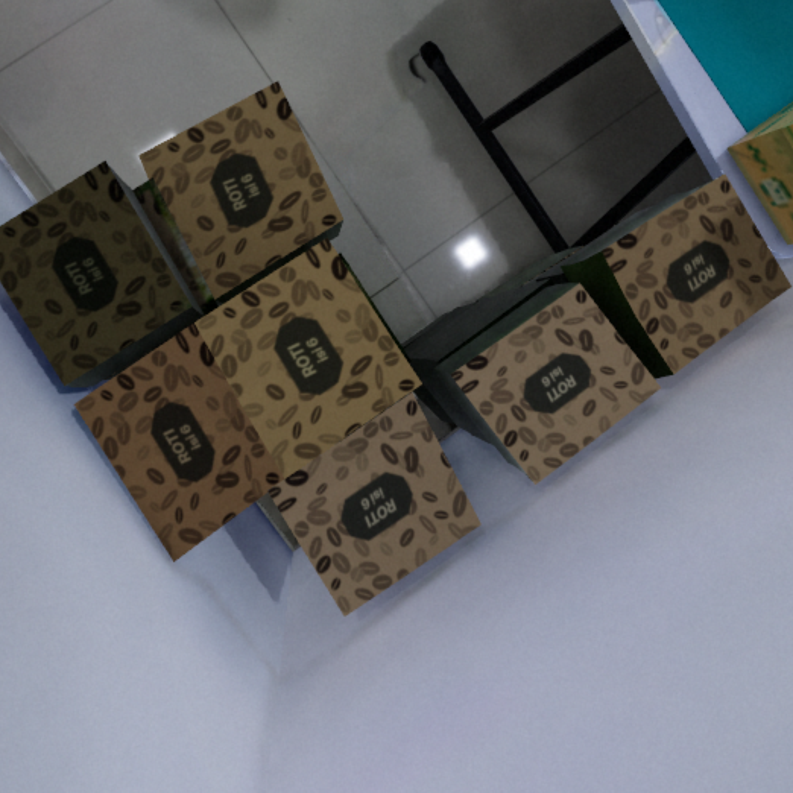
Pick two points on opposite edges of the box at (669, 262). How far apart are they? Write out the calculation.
Real size ≈ 13.6 cm
Edge pixels: (639, 215), (719, 340)
Apparent size = √((719 - 639)² + (340 - 215)²) = 148 px
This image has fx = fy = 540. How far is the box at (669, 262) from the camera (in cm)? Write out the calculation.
Distance from the camera = focal length × real size / apparent size = 540 × 13.6 / 148 = 49.6 cm
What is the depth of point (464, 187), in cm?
88.1
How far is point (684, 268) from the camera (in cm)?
46.8
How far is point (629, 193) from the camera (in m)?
0.727
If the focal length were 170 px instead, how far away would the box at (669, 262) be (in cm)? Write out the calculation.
Distance from the camera = focal length × real size / apparent size = 170 × 13.6 / 148 = 15.6 cm
